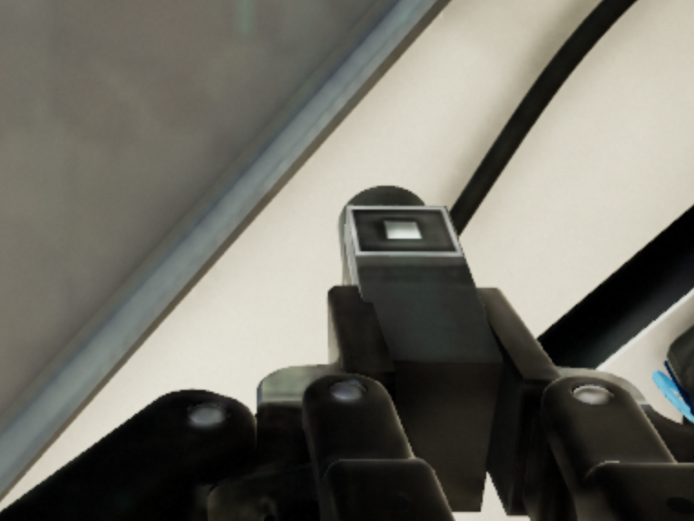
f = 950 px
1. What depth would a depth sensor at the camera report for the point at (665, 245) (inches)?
12.0 in
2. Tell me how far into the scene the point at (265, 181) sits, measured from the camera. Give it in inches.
9.5 in
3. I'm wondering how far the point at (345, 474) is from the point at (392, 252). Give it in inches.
3.0 in
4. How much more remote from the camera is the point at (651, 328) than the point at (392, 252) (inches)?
4.6 in
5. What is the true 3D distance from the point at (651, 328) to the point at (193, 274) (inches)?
5.3 in
